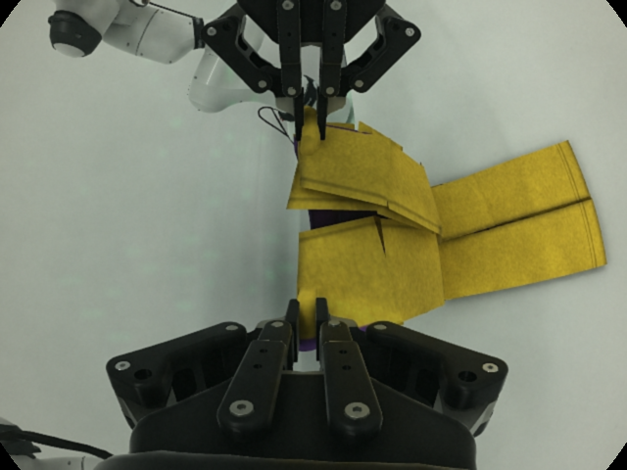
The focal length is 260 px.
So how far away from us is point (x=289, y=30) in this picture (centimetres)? 11.0 cm.
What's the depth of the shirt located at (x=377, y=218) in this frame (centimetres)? 18.9 cm.
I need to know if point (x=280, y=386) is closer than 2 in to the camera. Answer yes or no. No.
